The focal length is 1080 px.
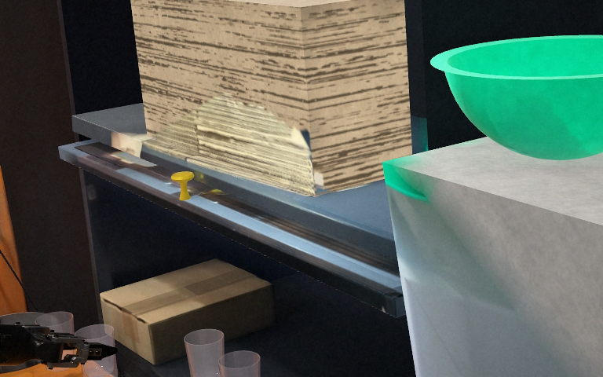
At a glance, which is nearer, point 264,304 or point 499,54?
point 499,54

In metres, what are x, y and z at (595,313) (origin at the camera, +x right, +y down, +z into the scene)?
(0.172, 0.073, 0.633)

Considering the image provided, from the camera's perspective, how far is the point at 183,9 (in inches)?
46.42

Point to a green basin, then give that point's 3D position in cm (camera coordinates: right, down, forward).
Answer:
[546,104], at (15.3, -5.2, 67.5)

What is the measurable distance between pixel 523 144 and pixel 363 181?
353mm

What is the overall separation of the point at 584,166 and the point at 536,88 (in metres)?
0.087

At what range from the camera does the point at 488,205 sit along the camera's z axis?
2.263 feet

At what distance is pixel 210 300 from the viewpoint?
151.7 centimetres

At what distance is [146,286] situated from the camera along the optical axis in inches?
62.43

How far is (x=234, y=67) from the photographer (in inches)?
43.66

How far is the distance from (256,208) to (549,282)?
20.42 inches

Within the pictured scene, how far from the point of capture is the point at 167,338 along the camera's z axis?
1.471m

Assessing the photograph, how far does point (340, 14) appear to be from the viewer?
1.003 metres

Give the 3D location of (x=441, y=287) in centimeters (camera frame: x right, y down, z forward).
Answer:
(9.8, 7.0, 75.9)

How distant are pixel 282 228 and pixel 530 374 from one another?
0.410 metres

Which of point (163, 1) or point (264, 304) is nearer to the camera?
point (163, 1)

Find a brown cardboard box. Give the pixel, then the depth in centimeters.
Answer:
(148, 306), 151.0 centimeters

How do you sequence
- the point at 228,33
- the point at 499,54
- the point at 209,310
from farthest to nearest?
the point at 209,310, the point at 228,33, the point at 499,54

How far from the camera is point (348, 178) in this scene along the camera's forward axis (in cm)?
104.4
